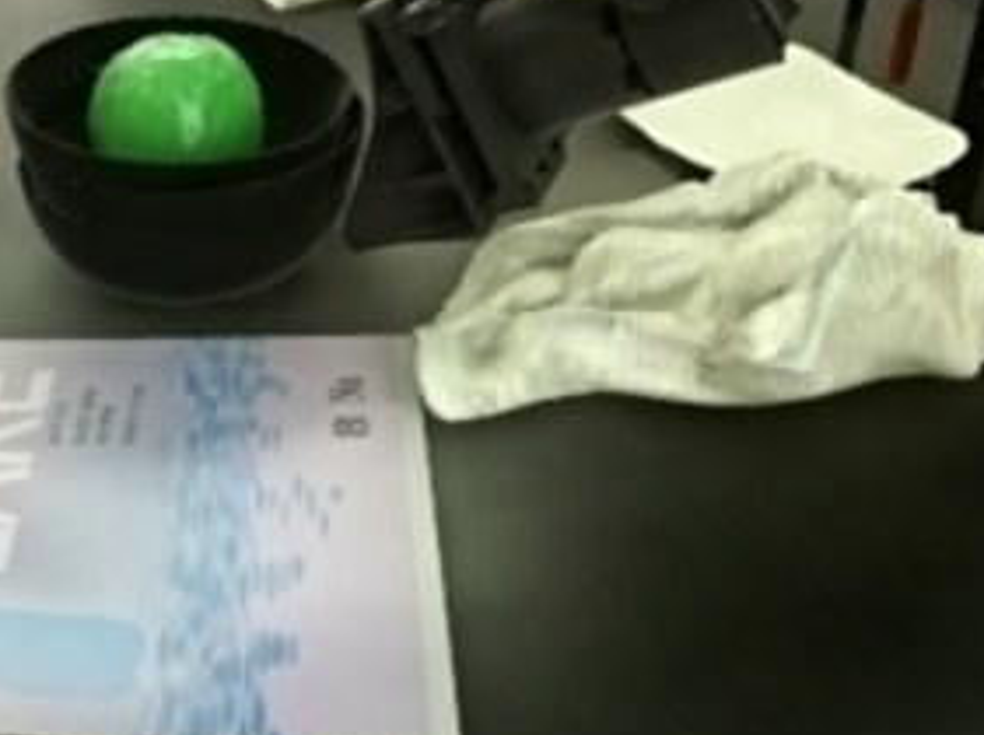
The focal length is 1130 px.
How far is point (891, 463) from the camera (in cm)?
44.5
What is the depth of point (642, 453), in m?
0.448
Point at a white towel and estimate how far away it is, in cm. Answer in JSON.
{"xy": [537, 299], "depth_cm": 49.7}
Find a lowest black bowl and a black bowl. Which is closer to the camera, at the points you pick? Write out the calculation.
Lowest black bowl: at (229, 264), depth: about 48.4 cm
Black bowl: at (285, 82), depth: about 58.2 cm
Comparison: 48.4 < 58.2
Closer: lowest black bowl
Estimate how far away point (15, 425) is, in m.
0.442
